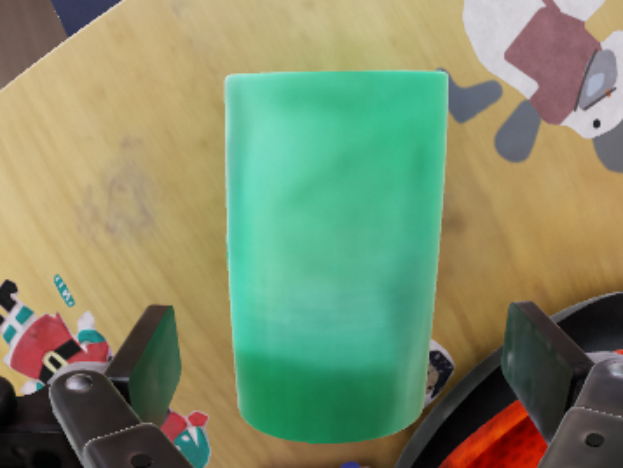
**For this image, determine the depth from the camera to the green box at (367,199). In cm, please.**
15.9 centimetres

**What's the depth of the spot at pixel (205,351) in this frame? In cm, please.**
27.2 centimetres

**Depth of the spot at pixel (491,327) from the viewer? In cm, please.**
26.7 centimetres

